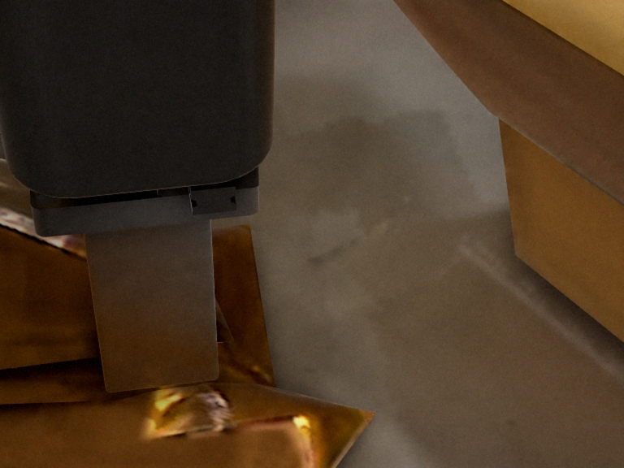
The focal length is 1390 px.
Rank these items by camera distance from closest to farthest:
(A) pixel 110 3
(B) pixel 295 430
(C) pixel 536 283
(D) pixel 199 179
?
(A) pixel 110 3
(D) pixel 199 179
(B) pixel 295 430
(C) pixel 536 283

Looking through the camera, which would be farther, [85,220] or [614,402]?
[614,402]

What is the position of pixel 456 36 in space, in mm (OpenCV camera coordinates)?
(28, -38, 270)

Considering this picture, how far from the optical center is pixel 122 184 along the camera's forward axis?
0.702ft

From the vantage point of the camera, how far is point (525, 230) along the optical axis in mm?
341

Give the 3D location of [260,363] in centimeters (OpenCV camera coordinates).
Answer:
(-1.2, 3.0, 31.8)

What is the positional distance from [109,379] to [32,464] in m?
0.023

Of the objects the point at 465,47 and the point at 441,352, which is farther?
the point at 441,352

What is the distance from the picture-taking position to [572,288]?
337 millimetres

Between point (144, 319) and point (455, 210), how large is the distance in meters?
0.122

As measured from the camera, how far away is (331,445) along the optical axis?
301 mm

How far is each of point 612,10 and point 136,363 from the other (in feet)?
0.411

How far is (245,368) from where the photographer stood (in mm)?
315

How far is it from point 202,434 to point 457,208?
11.1cm

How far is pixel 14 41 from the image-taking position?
19.5 centimetres

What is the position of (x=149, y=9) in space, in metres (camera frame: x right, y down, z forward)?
(-0.023, -0.031, 0.193)

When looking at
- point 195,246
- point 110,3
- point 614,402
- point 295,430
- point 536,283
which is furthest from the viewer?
point 536,283

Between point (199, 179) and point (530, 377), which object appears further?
point (530, 377)

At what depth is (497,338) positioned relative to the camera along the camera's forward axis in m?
0.336

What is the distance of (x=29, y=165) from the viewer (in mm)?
211

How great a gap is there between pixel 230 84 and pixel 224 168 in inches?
0.62

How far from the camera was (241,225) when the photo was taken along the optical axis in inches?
14.09
